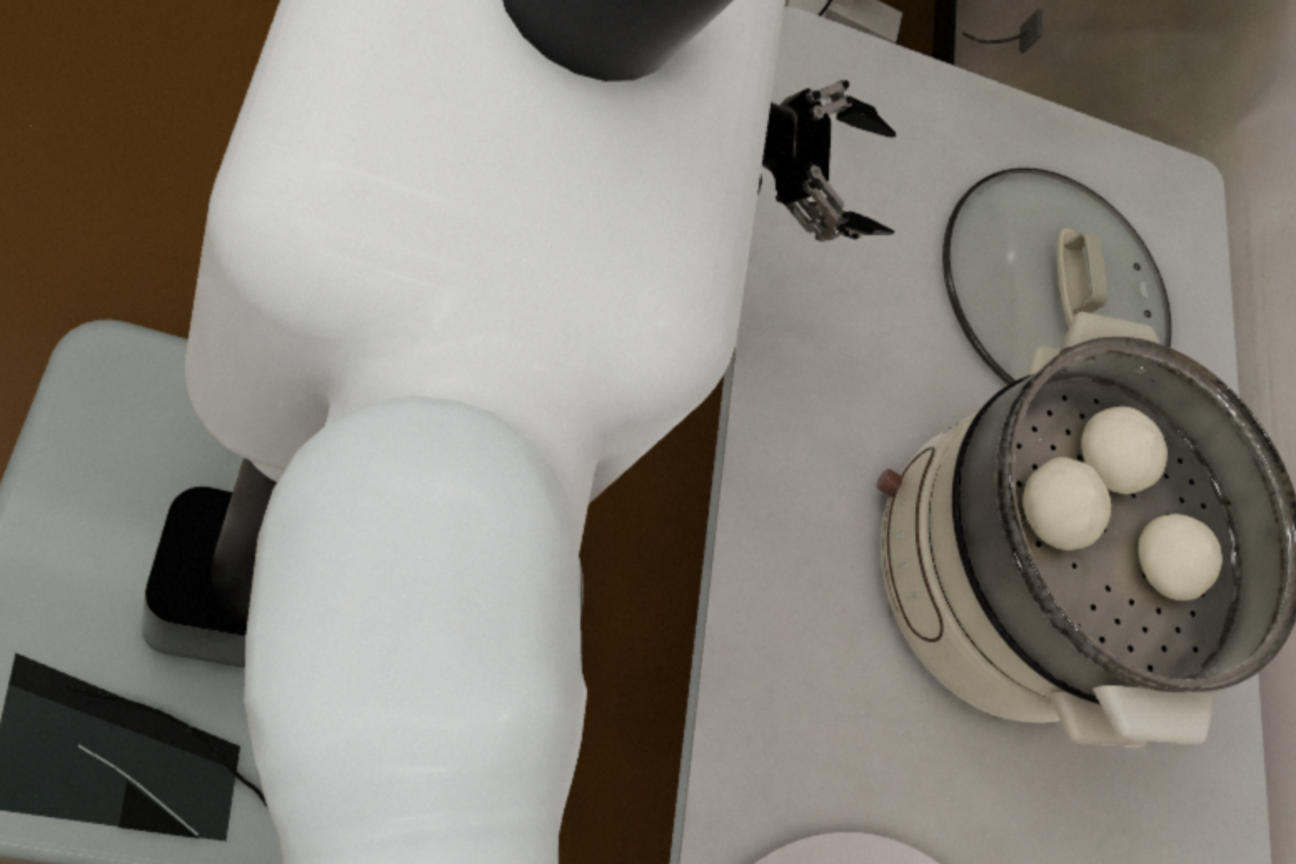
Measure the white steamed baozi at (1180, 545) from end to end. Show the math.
Physical size ≈ 7.1 cm
Edges: (1180, 515), (1180, 600)
Size in the image = 600 − 515 = 85 px
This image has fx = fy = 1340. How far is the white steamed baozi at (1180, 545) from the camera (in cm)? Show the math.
Distance = focal length × physical size / size in the image = 1340 × 7.1 / 85 = 111.9 cm
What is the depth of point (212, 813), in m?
1.36
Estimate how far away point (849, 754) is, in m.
1.14
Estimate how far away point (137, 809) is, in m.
1.33
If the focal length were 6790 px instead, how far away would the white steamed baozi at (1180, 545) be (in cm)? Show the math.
Distance = focal length × physical size / size in the image = 6790 × 7.1 / 85 = 567.2 cm
